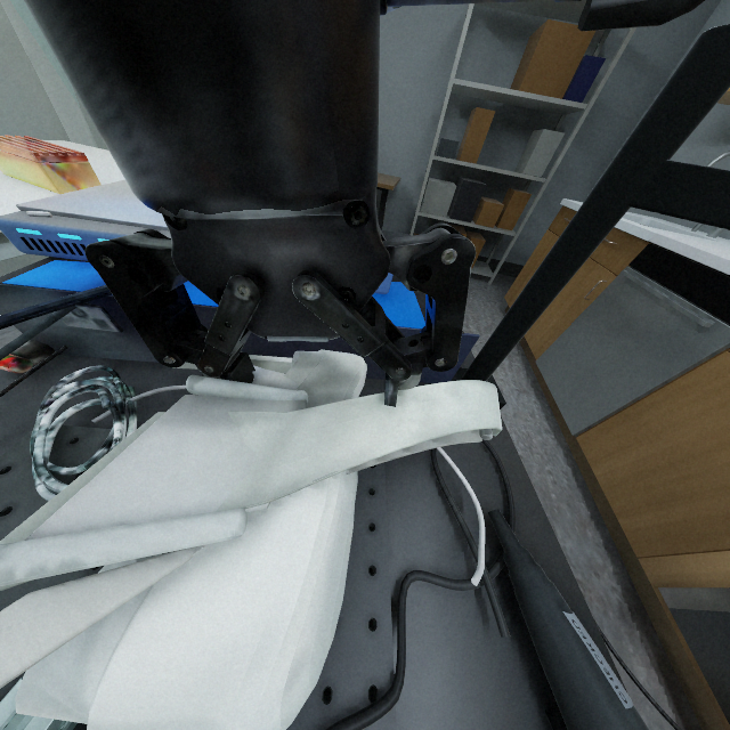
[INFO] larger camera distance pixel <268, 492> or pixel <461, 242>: pixel <268, 492>
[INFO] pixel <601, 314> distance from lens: 43.0in
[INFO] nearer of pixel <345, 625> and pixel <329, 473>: pixel <329, 473>
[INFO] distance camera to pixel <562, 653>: 5.3in
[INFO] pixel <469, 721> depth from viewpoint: 5.2in
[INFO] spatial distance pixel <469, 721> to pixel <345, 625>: 3.4in
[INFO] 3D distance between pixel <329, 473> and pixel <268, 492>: 1.0in
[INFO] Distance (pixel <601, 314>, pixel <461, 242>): 60.1in
